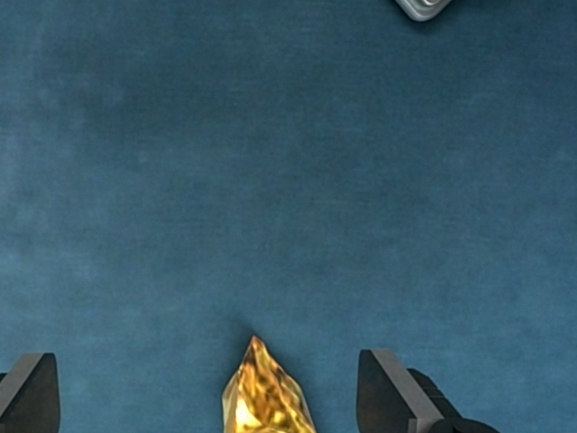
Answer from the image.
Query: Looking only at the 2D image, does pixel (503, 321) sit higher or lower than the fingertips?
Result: higher
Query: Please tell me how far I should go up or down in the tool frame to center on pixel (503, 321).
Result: down by 4.0 cm
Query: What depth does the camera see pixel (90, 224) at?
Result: 29.6 cm
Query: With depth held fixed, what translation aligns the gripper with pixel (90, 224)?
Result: left by 5.9 cm and up by 1.2 cm
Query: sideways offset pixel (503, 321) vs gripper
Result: right by 15.4 cm
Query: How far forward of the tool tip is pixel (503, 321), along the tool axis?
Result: 15.2 cm
